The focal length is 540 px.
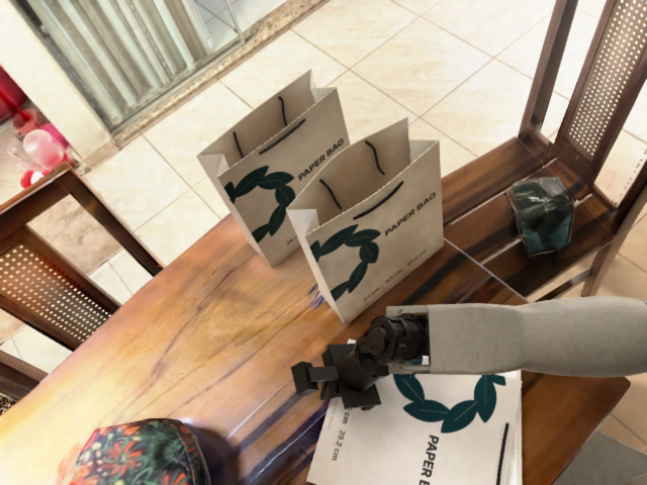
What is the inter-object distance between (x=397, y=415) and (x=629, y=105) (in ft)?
2.71

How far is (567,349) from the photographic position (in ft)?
2.23

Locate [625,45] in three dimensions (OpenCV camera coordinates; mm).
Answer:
(607, -395, 1092)

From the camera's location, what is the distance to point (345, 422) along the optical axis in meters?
0.89

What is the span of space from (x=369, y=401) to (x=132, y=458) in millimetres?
390

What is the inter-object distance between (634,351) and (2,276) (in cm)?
101.6

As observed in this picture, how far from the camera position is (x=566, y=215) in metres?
1.32

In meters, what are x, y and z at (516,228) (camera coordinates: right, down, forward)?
(0.502, -0.036, 1.415)

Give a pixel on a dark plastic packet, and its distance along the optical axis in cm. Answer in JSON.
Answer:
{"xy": [541, 197], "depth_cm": 132.4}

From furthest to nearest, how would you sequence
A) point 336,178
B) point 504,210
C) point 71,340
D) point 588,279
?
point 588,279, point 504,210, point 71,340, point 336,178

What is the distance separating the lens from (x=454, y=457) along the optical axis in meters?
0.83

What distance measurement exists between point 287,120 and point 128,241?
0.42 metres

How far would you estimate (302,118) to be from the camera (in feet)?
2.83

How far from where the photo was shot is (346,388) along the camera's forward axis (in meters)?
0.82

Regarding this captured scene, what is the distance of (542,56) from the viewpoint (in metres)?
1.32

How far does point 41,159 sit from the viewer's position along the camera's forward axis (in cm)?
229.4

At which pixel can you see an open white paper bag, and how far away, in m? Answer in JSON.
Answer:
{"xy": [384, 230], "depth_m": 0.846}

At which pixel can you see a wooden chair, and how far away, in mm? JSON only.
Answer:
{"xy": [54, 182], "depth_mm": 920}

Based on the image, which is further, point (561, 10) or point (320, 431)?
point (561, 10)

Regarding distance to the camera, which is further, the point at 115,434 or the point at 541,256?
the point at 541,256
